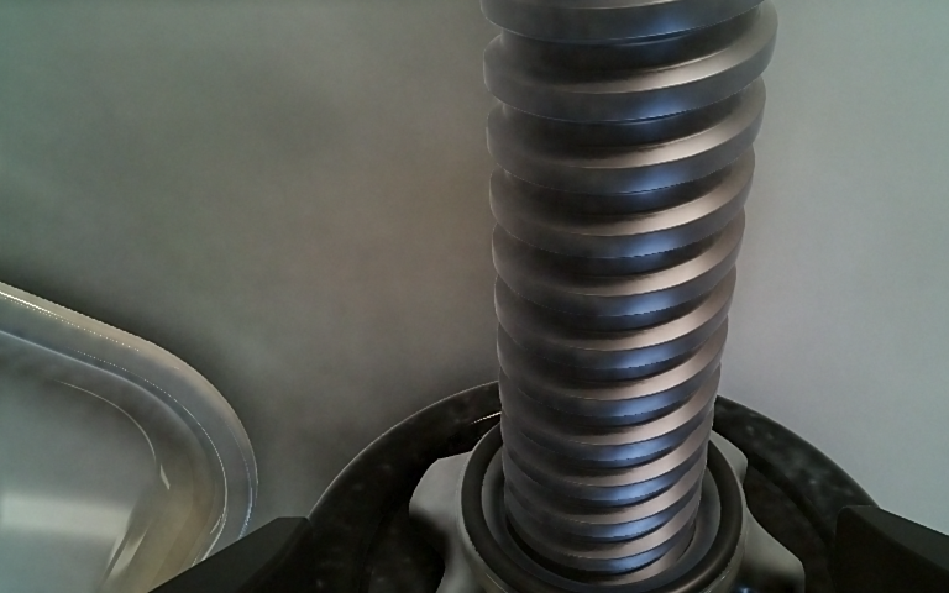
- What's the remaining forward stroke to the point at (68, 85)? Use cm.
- 3.1 centimeters
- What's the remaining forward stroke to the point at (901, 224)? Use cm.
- 5.5 centimeters
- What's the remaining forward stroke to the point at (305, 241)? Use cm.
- 4.2 centimeters
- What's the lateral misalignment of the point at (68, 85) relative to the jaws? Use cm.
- 7.3 centimeters to the left
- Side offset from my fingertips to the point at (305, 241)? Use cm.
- 4.1 centimeters to the left
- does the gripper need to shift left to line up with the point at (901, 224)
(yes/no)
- no
